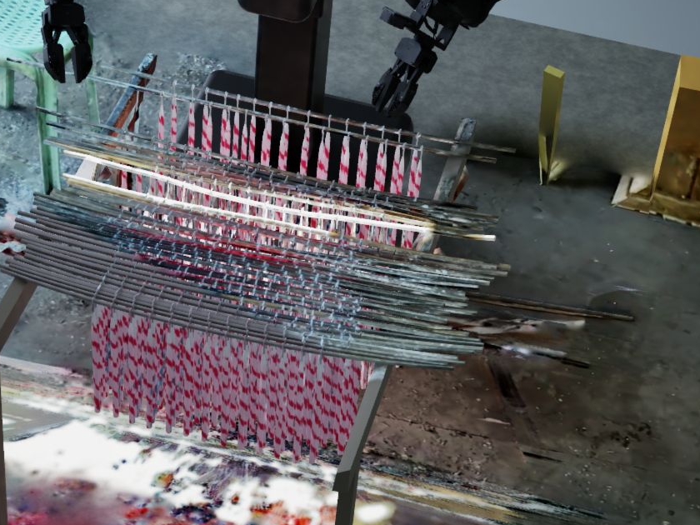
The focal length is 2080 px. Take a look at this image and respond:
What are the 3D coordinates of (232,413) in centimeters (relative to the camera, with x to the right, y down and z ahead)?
(-25.2, 32.3, 443.9)

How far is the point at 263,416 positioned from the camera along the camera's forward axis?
435.4 centimetres

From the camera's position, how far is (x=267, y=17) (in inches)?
197.03

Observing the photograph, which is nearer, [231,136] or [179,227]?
[179,227]

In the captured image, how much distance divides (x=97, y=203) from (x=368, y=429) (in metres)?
0.84

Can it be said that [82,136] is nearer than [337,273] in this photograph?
No

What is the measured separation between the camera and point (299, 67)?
5.07m

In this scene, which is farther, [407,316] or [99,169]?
[99,169]

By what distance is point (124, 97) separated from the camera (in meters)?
4.77

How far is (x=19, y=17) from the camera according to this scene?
212.28 inches

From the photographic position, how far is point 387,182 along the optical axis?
17.367ft

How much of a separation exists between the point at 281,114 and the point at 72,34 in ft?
2.53

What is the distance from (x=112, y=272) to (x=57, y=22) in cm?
59.5

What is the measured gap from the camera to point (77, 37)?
4.56 meters

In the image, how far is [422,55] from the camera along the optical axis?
4484 millimetres

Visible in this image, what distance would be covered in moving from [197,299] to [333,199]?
0.42m

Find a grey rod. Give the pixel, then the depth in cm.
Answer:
(380, 192), 457.0 cm

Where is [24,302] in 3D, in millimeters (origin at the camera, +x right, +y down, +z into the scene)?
(-678, 84, 4324)
